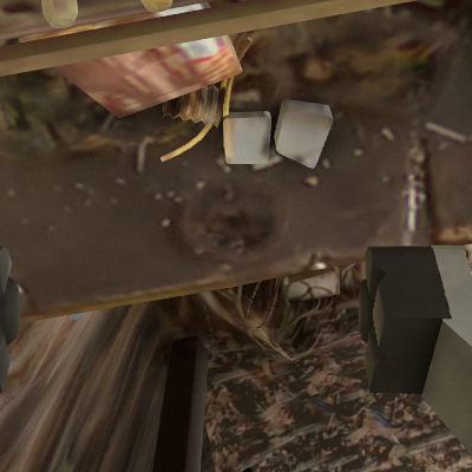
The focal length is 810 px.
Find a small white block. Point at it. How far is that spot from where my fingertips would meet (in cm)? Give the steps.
Where the fingertips would meet: pixel (188, 267), depth ≈ 13.4 cm
Small white block: pixel (314, 124), depth ≈ 28.5 cm
Ahead = object depth − fingertip depth = 28.5 − 13.4 = 15.1 cm
Right of the fingertips ≈ 3.7 cm
Down from the fingertips ≈ -4.5 cm
Total distance = √(ahead² + right² + down²) = √(15.1² + 3.7² + (-4.5)²) = 16.2 cm
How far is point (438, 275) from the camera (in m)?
0.120
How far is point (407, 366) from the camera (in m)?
0.121
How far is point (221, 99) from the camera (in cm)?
27.7
